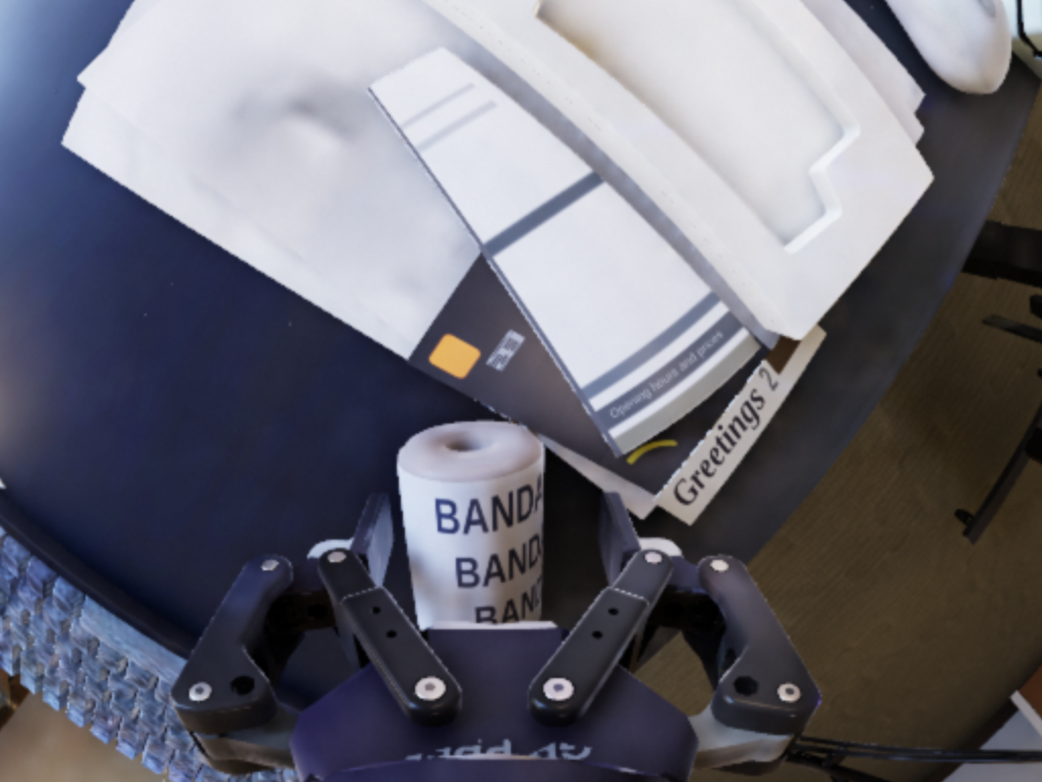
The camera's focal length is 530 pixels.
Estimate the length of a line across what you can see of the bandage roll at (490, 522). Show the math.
Physical span: about 4.4 cm
Edges: (404, 527), (543, 520)
Span in the image = sqrt((543 - 404)^2 + (527 - 520)^2) = 139 px
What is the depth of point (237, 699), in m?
0.088
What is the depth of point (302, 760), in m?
0.080
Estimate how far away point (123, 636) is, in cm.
19.7
